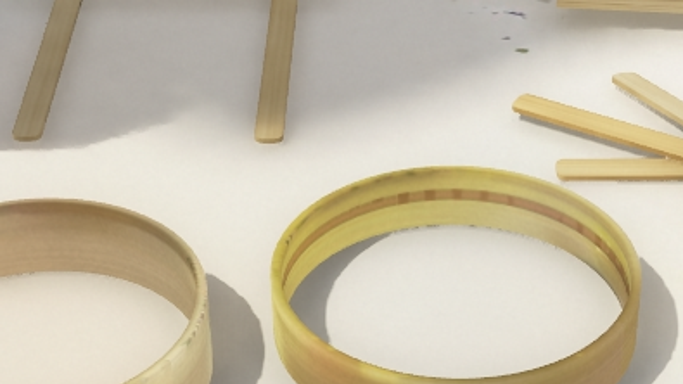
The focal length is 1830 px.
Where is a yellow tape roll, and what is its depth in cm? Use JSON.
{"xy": [339, 379], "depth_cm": 44.0}
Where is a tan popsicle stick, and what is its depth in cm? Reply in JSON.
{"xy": [670, 172], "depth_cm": 53.2}
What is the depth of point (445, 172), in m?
0.50
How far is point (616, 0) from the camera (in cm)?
59.6
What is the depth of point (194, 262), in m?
0.46
